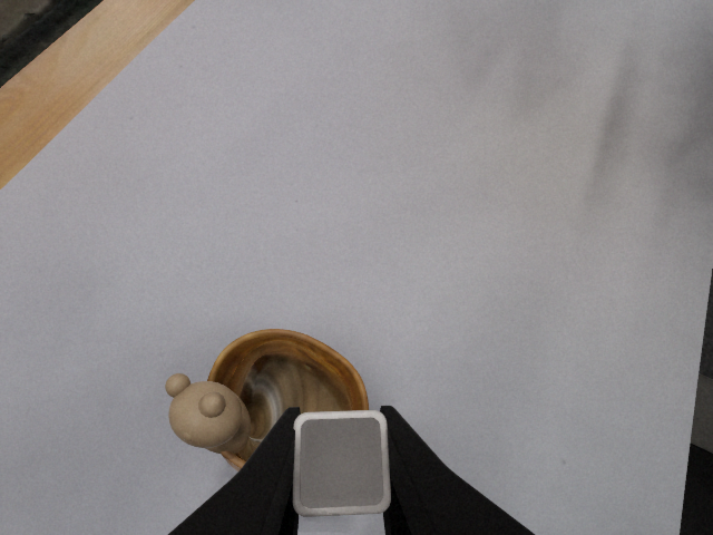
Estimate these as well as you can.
will need to grip the white tube, how wide is it
[1] 8.2 centimeters
[2] 0.9 centimeters
[3] 4.0 centimeters
[4] 1.9 centimeters
4
What depth would a depth sensor at the camera report for the white tube?
[1] 10.6 centimeters
[2] 7.1 centimeters
[3] 3.2 centimeters
[4] 4.7 centimeters
1
